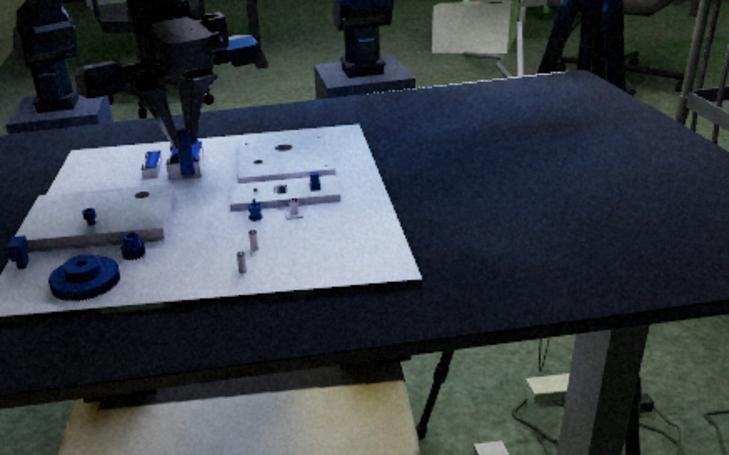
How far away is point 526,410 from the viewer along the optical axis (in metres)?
1.709

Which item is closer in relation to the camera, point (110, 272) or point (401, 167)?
point (110, 272)

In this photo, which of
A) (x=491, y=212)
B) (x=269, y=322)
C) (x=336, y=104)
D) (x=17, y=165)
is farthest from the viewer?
(x=336, y=104)

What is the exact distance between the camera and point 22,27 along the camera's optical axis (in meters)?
0.993

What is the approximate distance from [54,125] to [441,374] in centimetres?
91.6

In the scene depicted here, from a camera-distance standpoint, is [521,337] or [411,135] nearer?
[521,337]

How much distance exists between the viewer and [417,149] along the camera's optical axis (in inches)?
34.77

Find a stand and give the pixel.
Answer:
(608,50)

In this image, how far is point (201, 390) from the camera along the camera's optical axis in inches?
52.58

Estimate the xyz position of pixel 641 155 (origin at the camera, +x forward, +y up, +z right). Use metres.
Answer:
(0.844, 0.080, 0.306)

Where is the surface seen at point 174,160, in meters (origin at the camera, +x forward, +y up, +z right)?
(0.801, 0.077, -0.220)

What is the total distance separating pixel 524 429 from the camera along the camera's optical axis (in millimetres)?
1657

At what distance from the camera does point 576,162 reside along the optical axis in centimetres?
83.4

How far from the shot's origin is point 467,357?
6.172ft

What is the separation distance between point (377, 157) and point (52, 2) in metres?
0.525

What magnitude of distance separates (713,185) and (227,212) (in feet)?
1.624

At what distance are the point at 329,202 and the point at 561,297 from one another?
10.13 inches

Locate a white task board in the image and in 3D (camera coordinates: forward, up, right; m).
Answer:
(337, 235), at (0.683, -0.008, -0.027)

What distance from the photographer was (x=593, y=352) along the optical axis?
99.9 centimetres
